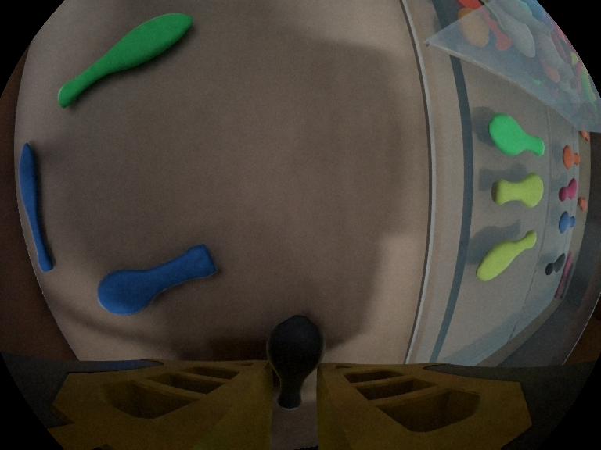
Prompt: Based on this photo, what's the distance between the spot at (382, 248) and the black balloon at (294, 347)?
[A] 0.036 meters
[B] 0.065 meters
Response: [A]

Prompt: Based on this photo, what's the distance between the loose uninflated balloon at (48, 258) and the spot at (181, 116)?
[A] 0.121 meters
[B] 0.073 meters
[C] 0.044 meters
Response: [B]

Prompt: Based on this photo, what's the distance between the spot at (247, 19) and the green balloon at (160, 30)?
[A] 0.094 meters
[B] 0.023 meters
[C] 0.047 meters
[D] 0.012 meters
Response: [B]

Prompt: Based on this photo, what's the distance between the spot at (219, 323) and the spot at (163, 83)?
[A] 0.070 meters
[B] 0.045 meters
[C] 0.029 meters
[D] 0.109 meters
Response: [A]

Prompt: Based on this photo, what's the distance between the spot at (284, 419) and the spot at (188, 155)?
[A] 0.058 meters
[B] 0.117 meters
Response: [B]

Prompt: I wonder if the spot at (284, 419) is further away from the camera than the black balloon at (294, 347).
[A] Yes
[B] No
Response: [A]

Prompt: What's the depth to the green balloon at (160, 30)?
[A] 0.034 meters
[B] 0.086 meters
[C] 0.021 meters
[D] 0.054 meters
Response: [A]

